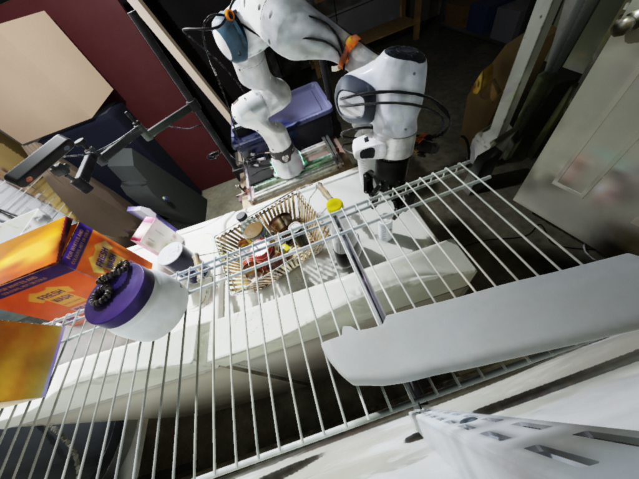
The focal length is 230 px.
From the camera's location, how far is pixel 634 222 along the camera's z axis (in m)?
1.02

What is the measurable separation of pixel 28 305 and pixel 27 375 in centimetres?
56.7

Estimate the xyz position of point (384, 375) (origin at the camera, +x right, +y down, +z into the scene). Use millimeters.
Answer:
(67, 140, 239)

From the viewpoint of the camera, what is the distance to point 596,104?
94.7 cm

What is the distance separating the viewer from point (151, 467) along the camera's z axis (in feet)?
4.32

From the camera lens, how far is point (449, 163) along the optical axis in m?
2.06

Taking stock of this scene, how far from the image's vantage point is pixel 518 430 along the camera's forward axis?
0.06 m

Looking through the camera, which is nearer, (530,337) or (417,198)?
(530,337)

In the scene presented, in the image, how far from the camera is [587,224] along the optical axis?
1.20 metres

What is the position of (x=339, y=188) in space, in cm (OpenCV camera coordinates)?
(7.9, -19.8, 90.1)

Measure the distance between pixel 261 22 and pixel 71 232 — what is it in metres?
0.82

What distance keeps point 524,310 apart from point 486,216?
177.1cm

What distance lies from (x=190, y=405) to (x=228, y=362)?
0.71 meters

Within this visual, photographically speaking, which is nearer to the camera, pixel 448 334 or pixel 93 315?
pixel 448 334

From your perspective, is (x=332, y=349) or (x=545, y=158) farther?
(x=545, y=158)

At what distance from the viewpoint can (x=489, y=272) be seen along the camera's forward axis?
145.4cm

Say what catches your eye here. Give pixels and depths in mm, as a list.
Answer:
- white container (153, 327): 328 mm
- coiled hair ties (104, 287): 315 mm
- basket (324, 193): 712 mm

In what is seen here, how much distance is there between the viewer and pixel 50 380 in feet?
1.18
